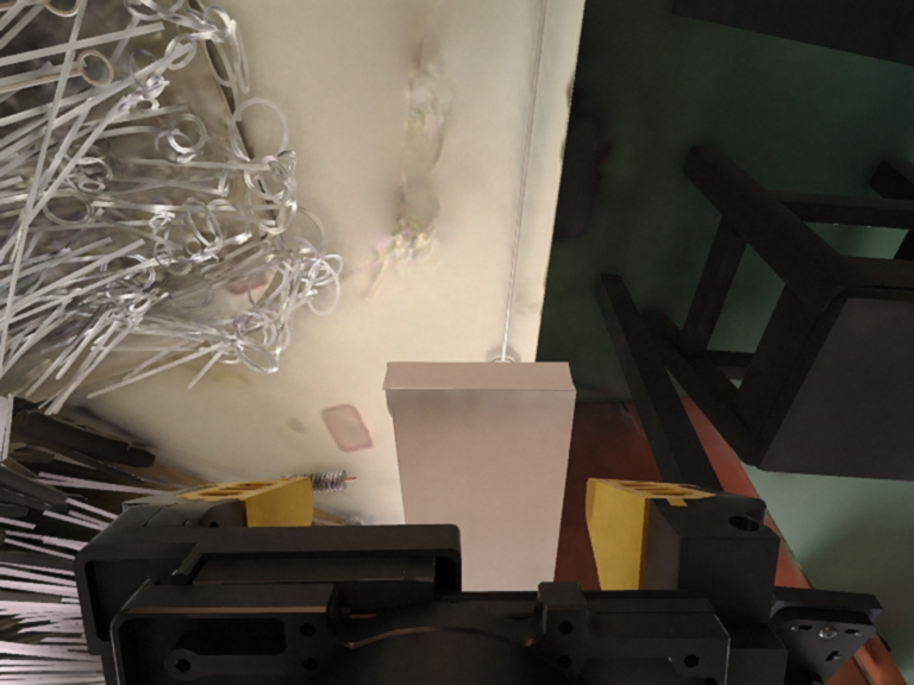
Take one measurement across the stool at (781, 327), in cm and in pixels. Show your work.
Physical size ≈ 38.3 cm
Opposite edges: (772, 471), (791, 191)
Apparent size = √((791 − 772)² + (471 − 191)²) = 281 px
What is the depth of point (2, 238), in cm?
24.4
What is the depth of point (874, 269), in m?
0.62
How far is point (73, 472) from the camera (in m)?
0.33
